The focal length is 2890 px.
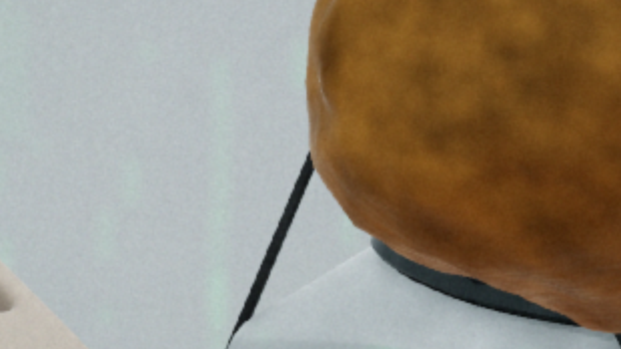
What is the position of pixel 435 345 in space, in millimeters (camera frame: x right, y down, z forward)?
(39, 53, 899)

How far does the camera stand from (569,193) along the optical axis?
28.7 centimetres

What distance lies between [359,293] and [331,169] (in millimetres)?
645

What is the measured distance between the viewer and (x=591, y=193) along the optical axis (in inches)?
11.30

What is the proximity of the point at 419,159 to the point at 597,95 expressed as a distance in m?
0.019

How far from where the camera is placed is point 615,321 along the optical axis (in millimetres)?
323

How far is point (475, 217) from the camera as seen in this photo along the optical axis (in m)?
0.289

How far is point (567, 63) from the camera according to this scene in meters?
0.280

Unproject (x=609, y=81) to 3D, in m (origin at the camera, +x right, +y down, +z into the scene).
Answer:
(0.029, -0.009, 0.280)

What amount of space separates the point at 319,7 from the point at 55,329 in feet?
0.867

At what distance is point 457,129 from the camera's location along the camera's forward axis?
0.283 m

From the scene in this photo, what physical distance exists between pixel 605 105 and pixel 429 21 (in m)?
0.020

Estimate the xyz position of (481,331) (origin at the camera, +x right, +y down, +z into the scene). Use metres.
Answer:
(0.053, 0.049, 0.894)

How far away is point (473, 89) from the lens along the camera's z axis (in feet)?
0.926

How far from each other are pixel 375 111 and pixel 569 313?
0.048m

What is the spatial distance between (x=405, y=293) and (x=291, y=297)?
0.076m

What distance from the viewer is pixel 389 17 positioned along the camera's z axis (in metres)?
0.289

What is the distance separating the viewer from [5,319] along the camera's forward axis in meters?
0.552
